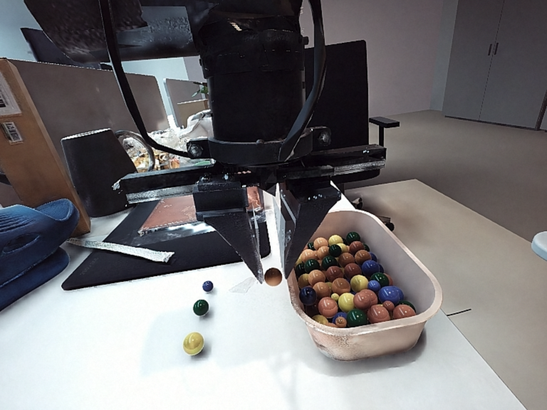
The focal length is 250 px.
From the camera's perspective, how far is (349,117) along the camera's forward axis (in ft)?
5.33

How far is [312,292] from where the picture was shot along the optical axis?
227mm

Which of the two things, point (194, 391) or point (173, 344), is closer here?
point (194, 391)

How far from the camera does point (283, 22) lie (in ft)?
0.38

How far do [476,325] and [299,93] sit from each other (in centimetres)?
128.5

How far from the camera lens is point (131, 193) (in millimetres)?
150

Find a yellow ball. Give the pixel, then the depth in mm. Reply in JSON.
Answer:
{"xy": [189, 344], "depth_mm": 219}

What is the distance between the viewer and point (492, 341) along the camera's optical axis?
3.059 ft

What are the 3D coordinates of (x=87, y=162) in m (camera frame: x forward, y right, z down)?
(0.502, -0.372, -0.085)

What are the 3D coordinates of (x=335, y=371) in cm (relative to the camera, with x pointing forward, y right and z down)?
(19.8, 4.9, 13.2)

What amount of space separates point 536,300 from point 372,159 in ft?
4.70

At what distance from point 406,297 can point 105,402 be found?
0.27 meters

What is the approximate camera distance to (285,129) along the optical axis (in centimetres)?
13.3

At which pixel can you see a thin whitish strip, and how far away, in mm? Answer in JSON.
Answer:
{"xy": [148, 252], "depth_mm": 361}

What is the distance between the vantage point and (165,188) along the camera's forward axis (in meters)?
0.15

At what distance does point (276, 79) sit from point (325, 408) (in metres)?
0.21

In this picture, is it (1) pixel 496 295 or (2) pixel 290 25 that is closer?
(2) pixel 290 25

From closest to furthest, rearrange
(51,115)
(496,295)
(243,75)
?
1. (243,75)
2. (51,115)
3. (496,295)

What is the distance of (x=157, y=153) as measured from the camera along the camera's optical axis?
2.494 feet
